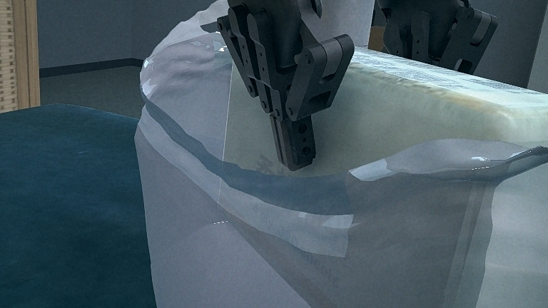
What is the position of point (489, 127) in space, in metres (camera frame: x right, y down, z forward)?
(0.093, -0.011, 0.229)

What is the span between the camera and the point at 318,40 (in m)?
0.265

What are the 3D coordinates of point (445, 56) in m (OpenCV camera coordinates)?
(0.125, -0.071, 0.386)

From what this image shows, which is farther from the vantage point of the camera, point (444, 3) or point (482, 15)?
point (444, 3)

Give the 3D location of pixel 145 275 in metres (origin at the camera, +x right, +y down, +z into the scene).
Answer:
(-0.104, 0.098, 0.428)

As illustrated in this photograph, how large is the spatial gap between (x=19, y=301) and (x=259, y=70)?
24.2cm

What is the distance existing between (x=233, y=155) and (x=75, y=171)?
0.262 meters

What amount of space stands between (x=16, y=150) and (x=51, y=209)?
7.75 inches

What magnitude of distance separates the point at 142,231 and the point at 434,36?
30.9cm

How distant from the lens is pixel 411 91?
10.73 inches

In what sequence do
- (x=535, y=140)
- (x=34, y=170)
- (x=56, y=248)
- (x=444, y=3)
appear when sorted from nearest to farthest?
(x=535, y=140) → (x=444, y=3) → (x=56, y=248) → (x=34, y=170)

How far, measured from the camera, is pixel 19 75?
1.541 metres

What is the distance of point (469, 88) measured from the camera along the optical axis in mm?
280

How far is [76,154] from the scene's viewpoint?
2.241 feet

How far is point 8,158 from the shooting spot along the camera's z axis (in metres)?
0.645

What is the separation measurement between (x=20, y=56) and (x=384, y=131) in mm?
1495

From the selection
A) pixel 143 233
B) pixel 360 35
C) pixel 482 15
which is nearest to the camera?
pixel 482 15

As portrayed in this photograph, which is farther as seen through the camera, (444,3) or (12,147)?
(12,147)

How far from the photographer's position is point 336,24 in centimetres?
75.5

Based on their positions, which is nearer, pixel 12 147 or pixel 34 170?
pixel 34 170

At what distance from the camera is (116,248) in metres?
0.464

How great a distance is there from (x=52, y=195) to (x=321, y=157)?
0.341 metres

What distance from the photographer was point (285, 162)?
0.343 m
